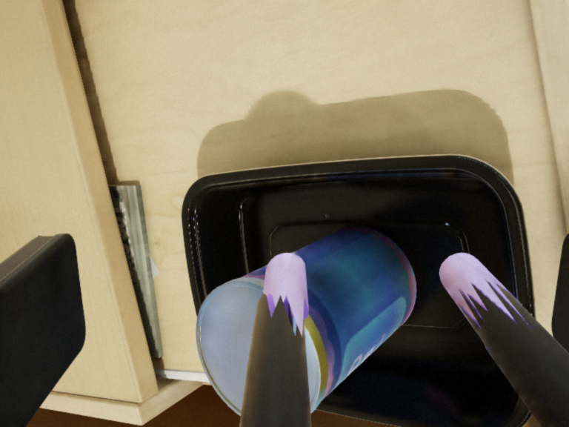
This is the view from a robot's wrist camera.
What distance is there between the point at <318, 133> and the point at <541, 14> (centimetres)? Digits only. 14.2
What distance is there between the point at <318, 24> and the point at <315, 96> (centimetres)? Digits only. 4.3
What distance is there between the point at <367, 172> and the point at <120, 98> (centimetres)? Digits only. 24.6
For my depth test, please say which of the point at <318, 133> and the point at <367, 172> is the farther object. point at <318, 133>
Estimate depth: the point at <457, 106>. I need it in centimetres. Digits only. 30.1
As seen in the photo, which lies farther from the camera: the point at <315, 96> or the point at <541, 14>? point at <315, 96>
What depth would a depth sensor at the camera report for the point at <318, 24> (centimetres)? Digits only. 33.7
